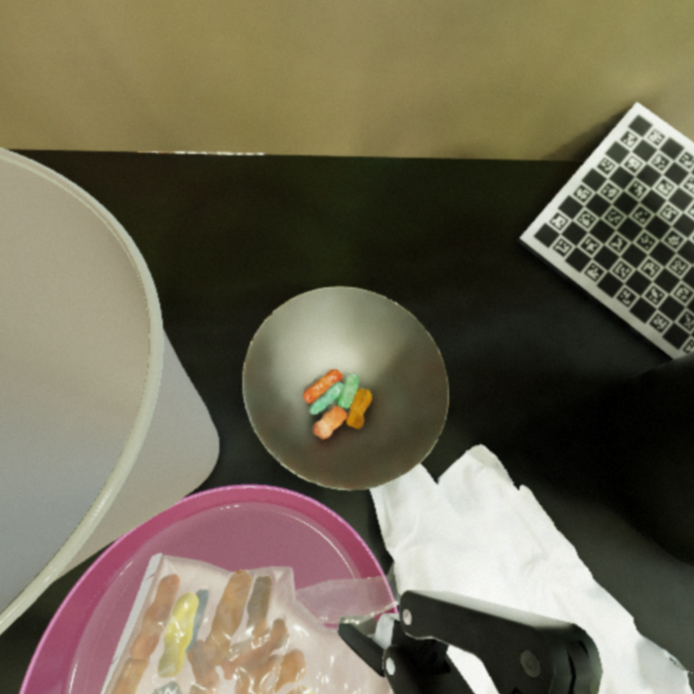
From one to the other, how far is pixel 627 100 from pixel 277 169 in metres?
0.382

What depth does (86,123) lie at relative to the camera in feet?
0.852

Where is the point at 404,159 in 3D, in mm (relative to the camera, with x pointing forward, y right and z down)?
(354, 60, -202)

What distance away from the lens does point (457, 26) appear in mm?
261

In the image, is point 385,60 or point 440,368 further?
point 385,60

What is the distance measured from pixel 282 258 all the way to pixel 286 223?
0.038 metres

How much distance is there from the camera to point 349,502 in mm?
208

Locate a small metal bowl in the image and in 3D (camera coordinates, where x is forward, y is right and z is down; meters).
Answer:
[408, 384], at (0.222, 0.042, 0.028)

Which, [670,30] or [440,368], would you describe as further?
[670,30]

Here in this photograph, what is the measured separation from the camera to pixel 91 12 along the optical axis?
20.7 centimetres

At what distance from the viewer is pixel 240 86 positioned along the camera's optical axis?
0.861 ft

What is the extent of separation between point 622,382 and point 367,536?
0.920 ft

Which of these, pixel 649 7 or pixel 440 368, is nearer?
pixel 440 368

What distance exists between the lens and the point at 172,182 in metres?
0.278

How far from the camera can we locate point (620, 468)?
25.1 centimetres

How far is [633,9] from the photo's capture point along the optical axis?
11.04 inches

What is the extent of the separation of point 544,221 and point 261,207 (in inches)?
11.32

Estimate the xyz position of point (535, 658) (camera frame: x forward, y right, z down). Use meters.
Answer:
(0.079, 0.050, 0.084)
